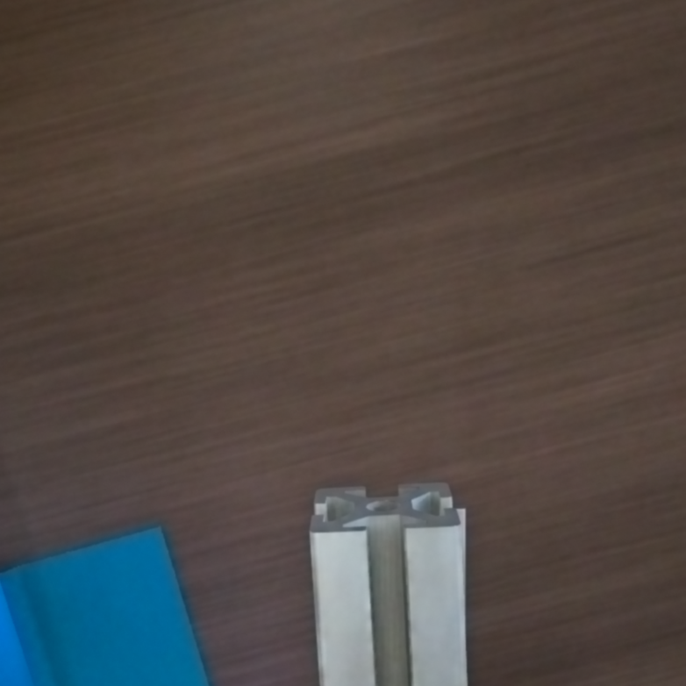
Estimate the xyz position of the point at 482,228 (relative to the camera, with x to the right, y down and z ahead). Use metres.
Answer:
(0.029, -0.024, 0.193)

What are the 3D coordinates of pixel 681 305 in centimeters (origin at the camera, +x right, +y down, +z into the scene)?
(7.2, -0.8, 19.5)

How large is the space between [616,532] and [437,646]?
0.300 ft

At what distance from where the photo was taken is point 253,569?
0.197 metres

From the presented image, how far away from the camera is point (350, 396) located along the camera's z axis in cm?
19.5

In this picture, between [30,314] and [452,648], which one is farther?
[30,314]

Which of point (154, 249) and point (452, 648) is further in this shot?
point (154, 249)

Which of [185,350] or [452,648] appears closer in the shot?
[452,648]

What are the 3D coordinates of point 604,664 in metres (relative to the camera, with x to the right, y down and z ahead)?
(0.058, 0.071, 0.201)

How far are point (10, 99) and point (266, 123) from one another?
52mm

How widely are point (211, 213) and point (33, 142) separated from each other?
39 mm

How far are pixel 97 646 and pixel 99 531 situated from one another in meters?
0.025

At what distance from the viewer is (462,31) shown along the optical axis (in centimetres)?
19.0

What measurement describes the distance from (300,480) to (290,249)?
4.9 cm

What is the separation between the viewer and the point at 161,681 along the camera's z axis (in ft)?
0.647

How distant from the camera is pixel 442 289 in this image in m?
0.193

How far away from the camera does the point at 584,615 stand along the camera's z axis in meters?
0.200

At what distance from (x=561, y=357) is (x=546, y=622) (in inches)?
2.29

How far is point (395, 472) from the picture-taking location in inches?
7.72

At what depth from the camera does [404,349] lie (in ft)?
0.637

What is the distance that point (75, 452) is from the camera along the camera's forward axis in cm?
19.4
